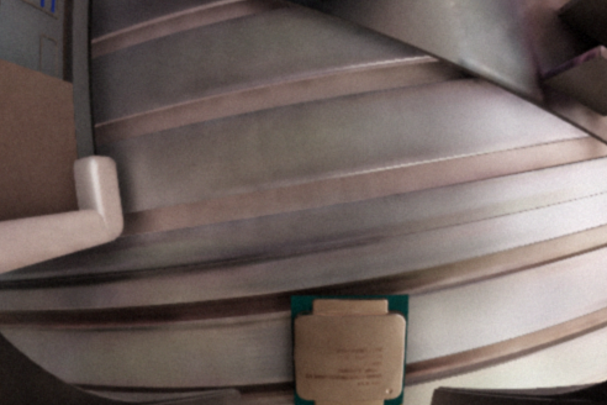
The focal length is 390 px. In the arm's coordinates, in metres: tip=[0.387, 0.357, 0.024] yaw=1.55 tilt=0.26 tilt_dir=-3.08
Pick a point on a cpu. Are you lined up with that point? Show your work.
Cpu: at (354, 356)
Going straight down, the gripper lands at: (336, 351)
Offset right in the image ≈ 0.007 m
Offset up in the image ≈ -0.002 m
Image right, in the arm's axes = (cos(yaw), sin(yaw)) = (cos(1.55), sin(1.55)) = (0.021, 1.000)
Image up, in the arm's axes = (-sin(yaw), cos(yaw)) = (-1.000, 0.021)
Move = offset right · image right + offset up · image up = 0.007 · (0.021, 1.000) + (-0.002) · (-1.000, 0.021) = (0.002, 0.007) m
Target = tip + move = (0.387, 0.357) + (0.002, 0.007) = (0.389, 0.364) m
Length of the move = √(0.002² + 0.007²) = 0.007 m
Lined up (within 0.02 m)? 0.007 < 0.02, so yes
